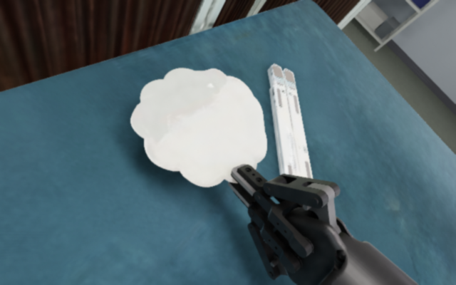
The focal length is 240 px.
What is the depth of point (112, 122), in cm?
31.4
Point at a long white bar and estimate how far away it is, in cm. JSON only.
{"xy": [288, 100], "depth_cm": 47.5}
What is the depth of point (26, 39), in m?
0.339
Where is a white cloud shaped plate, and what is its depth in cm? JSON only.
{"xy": [201, 147], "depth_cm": 26.9}
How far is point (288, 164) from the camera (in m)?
0.398
